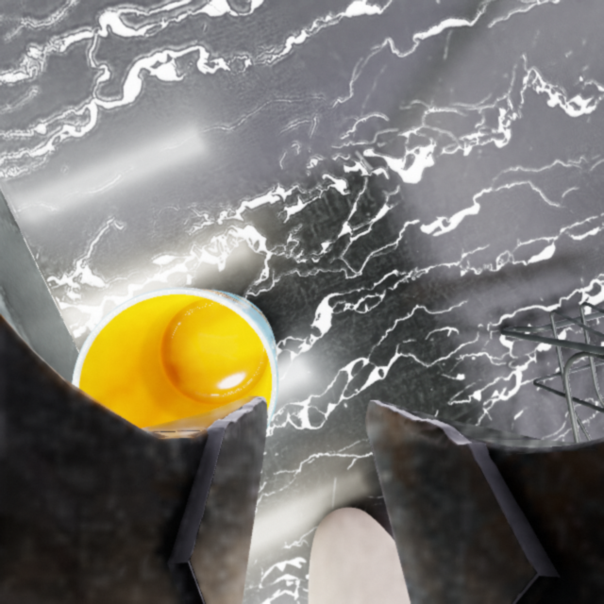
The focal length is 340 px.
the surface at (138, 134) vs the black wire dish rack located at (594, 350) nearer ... the black wire dish rack located at (594, 350)
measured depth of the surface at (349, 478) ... 27.2 cm
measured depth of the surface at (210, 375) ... 25.2 cm
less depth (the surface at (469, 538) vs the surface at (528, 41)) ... the surface at (469, 538)
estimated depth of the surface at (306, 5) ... 26.3 cm
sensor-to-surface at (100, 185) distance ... 25.2 cm
